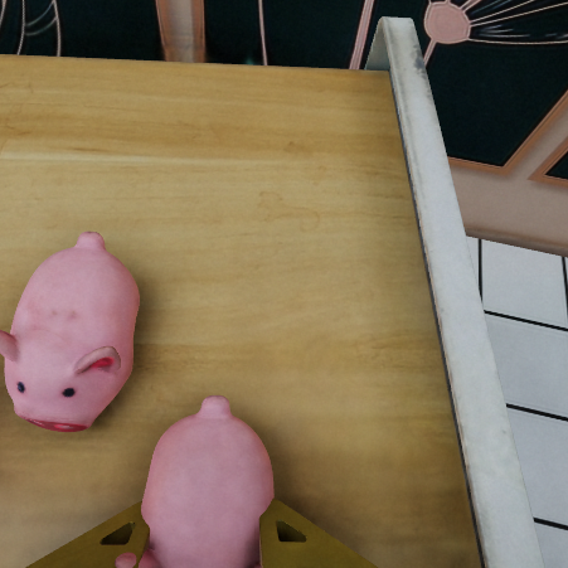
Distance the end effector must still advance to draw even with the pink pig toy at (x=78, y=363)?

1.6 cm

Using the camera on the wrist, should the hand be nudged up or down to point right at the pink pig toy at (x=78, y=363)?

up

If I wanted my jaws lined up with the pink pig toy at (x=78, y=363), how far would I slide sideways?

3.0 cm left

